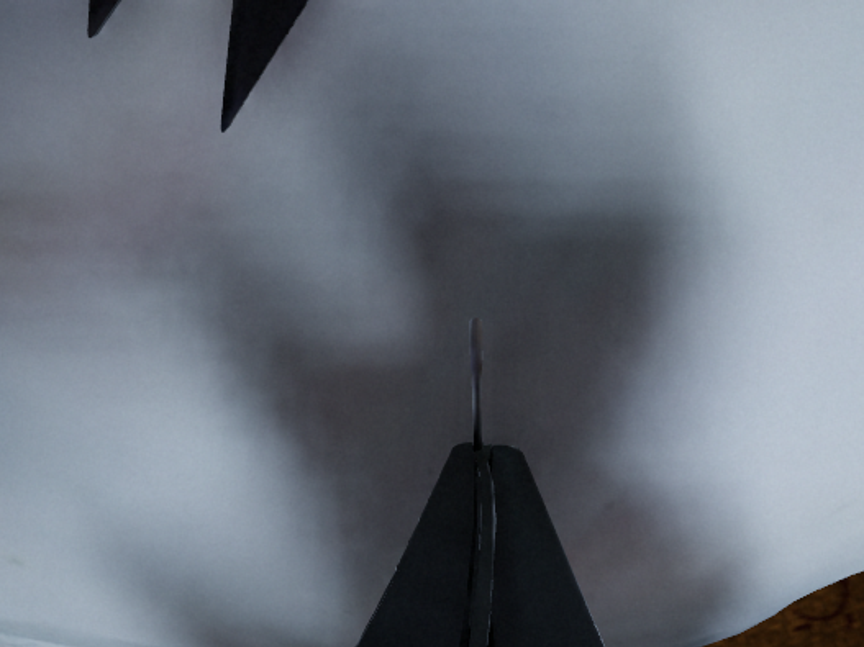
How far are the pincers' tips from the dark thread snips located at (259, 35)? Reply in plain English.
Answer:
I'd put it at 0.054 m.
